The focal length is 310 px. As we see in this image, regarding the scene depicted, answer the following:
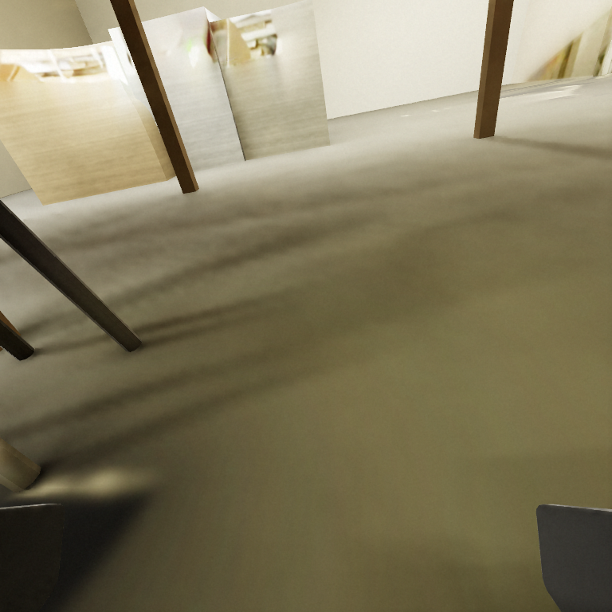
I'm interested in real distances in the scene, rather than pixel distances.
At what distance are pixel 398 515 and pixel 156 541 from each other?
0.171 meters

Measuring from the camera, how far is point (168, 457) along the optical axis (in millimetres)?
275

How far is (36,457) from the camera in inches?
11.79

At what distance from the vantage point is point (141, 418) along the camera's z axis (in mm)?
317

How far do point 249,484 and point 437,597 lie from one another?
0.139 metres

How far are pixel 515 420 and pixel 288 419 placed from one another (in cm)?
18.9

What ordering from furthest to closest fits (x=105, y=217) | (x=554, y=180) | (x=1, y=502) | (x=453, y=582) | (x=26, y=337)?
1. (x=105, y=217)
2. (x=554, y=180)
3. (x=26, y=337)
4. (x=1, y=502)
5. (x=453, y=582)

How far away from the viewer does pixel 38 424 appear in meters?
0.336

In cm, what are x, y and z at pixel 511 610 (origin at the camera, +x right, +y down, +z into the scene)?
(10.9, 16.1, 16.3)

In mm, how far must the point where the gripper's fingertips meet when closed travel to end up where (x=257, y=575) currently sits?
186

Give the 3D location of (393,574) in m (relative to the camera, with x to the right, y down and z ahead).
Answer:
(0.052, 0.159, 0.183)

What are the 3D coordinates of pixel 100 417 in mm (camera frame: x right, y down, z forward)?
(-219, 119, 328)

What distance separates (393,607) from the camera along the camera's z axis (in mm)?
171

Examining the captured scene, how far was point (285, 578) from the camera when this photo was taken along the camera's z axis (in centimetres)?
19.0

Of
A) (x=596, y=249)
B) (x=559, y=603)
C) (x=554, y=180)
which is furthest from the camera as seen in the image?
(x=554, y=180)

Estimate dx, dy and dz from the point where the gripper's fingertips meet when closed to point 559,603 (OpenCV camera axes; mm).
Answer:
(45, 7, -5)

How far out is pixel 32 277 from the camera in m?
0.751

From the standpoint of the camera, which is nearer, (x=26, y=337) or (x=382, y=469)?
(x=382, y=469)

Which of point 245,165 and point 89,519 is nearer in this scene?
point 89,519

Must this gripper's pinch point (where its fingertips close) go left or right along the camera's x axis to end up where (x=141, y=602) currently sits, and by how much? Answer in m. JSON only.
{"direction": "left", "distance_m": 0.102}

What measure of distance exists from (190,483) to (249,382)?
0.108 metres

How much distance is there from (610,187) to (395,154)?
0.792 m

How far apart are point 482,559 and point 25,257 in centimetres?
45.4

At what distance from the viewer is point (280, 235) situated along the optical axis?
0.700 metres

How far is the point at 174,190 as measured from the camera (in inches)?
58.01

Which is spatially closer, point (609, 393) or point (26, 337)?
point (609, 393)

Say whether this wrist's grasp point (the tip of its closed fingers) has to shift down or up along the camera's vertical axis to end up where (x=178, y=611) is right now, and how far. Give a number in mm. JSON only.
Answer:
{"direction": "down", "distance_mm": 139}
